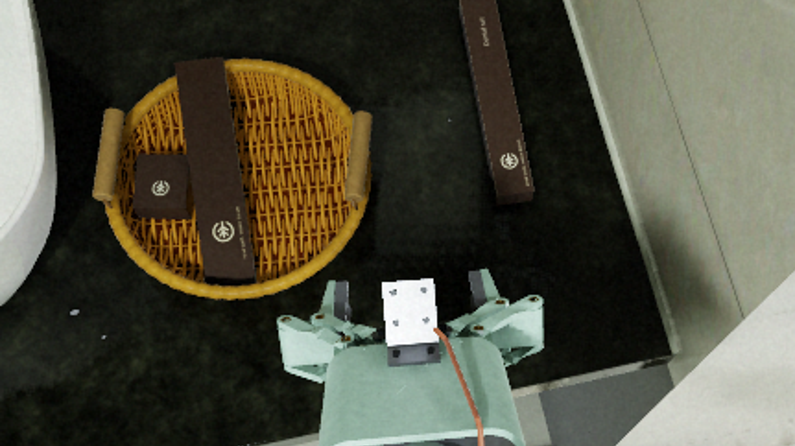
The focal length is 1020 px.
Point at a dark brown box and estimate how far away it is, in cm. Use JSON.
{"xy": [229, 203], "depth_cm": 81.2}
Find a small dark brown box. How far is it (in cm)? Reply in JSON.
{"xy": [174, 185], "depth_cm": 81.6}
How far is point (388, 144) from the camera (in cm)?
87.0
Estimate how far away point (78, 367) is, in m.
0.801
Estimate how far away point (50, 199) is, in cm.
74.7
